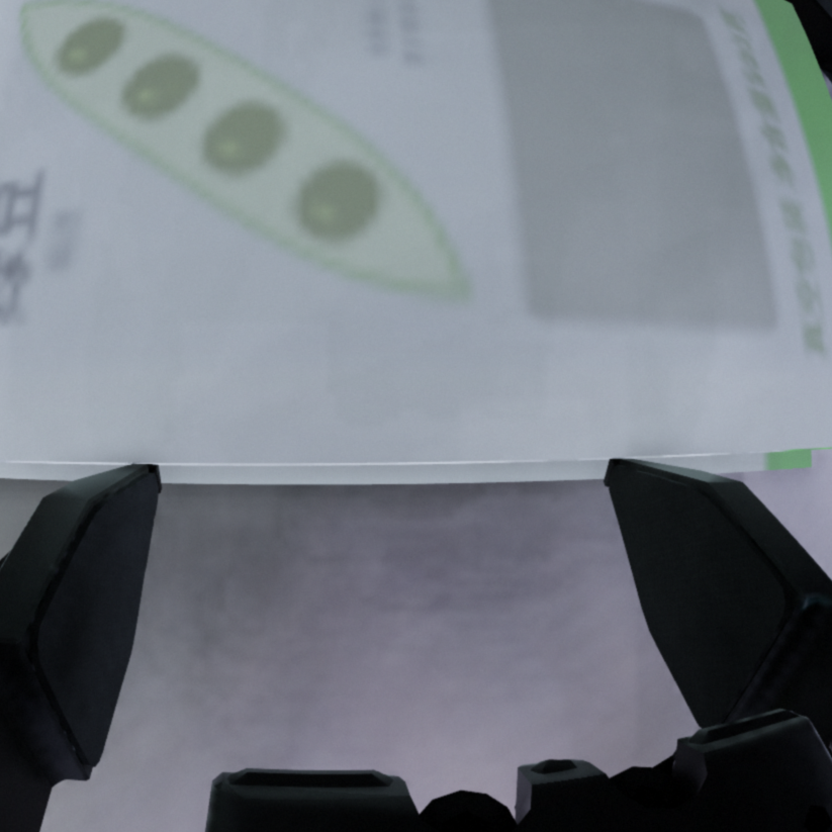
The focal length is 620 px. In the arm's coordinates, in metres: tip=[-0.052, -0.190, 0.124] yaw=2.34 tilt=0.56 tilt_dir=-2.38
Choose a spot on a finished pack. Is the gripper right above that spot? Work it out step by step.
Finished pack: at (123, 181)
Going straight down, the gripper lands at: (383, 474)
Error right in the image ~ -0.051 m
Error up in the image ~ 0.054 m
Image right, in the arm's axes = (cos(yaw), sin(yaw)) = (cos(2.34), sin(2.34)) = (-0.696, 0.718)
Image up, in the arm's axes = (-sin(yaw), cos(yaw)) = (-0.718, -0.696)
Move = error right * image right + error up * image up = -0.051 * (-0.696, 0.718) + 0.054 * (-0.718, -0.696) = (-0.003, -0.074) m
Target = tip + move = (-0.052, -0.190) + (-0.003, -0.074) = (-0.055, -0.264) m
Length of the move = sqrt((-0.003)**2 + (-0.074)**2) = 0.074 m
Lined up (within 0.02 m)? 0.074 >= 0.02, so no
